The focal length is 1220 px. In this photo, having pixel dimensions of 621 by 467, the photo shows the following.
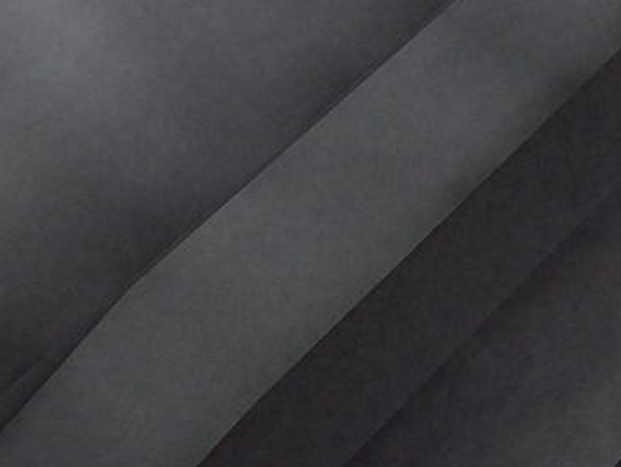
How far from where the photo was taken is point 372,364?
1.58 inches

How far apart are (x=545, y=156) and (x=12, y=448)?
0.020 metres

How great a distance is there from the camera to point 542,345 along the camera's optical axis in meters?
0.061

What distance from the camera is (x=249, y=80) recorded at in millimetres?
40

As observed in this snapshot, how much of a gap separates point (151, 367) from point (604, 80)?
0.059 ft

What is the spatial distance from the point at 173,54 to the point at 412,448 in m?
0.023

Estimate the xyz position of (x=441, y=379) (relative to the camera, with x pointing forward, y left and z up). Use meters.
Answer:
(0.053, -0.006, -0.006)

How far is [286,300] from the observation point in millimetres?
37

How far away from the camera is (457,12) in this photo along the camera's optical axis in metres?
0.043

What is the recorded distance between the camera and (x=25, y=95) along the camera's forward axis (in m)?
0.039

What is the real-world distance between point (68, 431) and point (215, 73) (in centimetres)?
1.3

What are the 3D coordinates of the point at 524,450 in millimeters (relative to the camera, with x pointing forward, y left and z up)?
(70, -12, -12)

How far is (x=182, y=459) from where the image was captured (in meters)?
0.035

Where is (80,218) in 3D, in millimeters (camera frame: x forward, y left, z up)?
(38, 7, 0)

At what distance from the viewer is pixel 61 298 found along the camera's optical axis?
37 millimetres

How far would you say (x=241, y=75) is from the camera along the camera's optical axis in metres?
0.041
